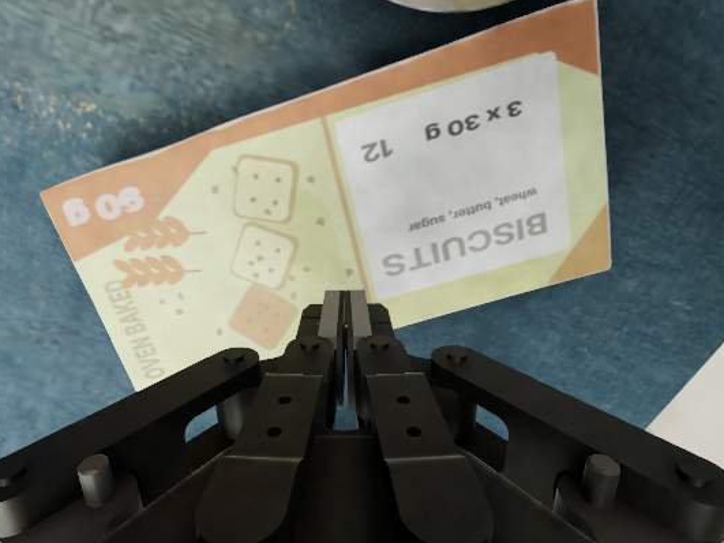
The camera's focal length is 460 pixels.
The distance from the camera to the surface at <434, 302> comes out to 0.186 m.
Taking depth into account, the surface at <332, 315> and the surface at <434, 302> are 0.064 m apart.
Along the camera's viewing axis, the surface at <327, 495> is 0.072 m out.
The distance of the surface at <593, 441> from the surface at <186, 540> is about 0.069 m.
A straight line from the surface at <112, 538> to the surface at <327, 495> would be 0.032 m long.
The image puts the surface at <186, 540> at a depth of 0.063 m.
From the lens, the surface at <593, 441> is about 0.083 m away.
